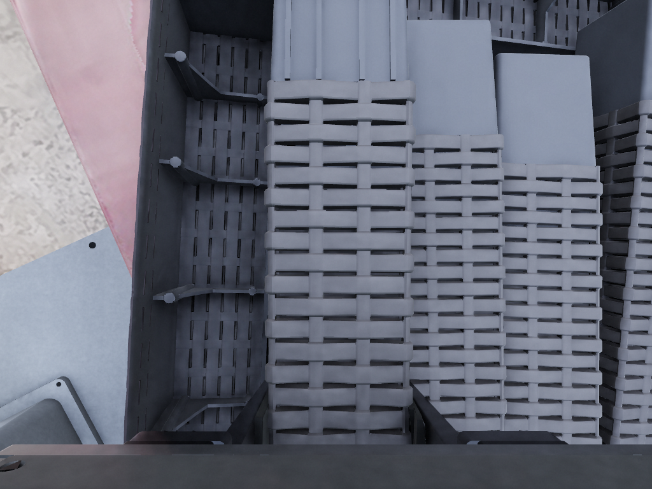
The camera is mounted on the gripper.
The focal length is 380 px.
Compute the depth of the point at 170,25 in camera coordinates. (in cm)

It's roughly 20.5 centimeters from the lens.

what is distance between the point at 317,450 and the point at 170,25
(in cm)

Just about 22.1 centimeters.

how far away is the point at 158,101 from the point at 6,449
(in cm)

Roughly 16.0 centimeters.

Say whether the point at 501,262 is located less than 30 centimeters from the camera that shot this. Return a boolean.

True

